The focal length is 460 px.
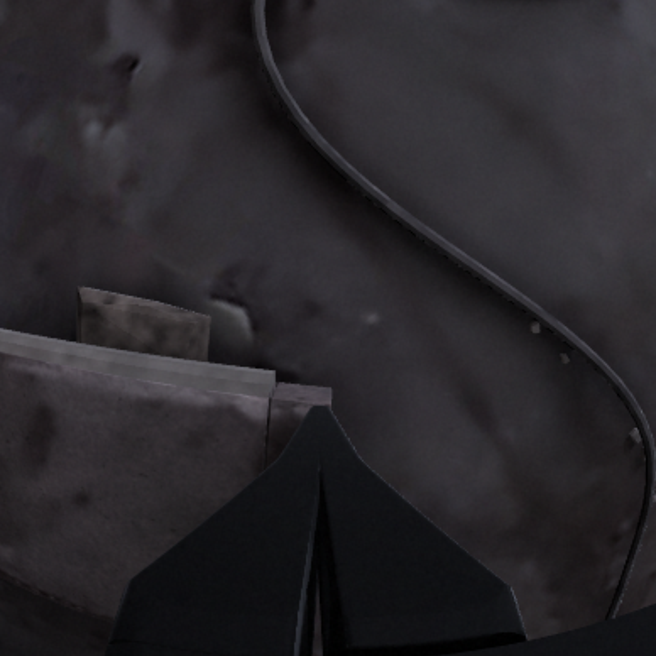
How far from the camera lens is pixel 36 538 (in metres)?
0.130

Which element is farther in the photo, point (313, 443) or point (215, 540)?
point (313, 443)

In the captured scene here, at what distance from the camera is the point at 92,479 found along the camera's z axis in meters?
0.125

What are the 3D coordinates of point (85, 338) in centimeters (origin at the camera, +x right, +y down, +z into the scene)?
(-7.8, 0.5, 13.3)

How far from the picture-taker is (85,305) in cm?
13.1

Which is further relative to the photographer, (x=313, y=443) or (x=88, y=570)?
(x=88, y=570)

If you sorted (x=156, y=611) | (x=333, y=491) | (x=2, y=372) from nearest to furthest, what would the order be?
(x=156, y=611) < (x=333, y=491) < (x=2, y=372)

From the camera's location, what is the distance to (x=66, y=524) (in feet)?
0.421

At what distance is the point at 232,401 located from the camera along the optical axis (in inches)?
4.69

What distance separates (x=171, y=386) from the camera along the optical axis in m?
0.119

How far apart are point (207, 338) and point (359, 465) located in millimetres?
81

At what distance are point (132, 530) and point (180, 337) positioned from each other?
0.213 ft

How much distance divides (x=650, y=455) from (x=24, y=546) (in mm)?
244

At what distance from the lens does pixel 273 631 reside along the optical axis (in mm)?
38

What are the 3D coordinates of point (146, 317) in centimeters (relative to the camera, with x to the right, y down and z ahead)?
(-5.6, -0.3, 13.2)

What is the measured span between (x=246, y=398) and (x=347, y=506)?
6.2 cm

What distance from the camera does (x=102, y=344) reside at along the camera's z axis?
13.3 centimetres

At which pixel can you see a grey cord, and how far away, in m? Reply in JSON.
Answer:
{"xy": [528, 305], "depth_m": 0.143}
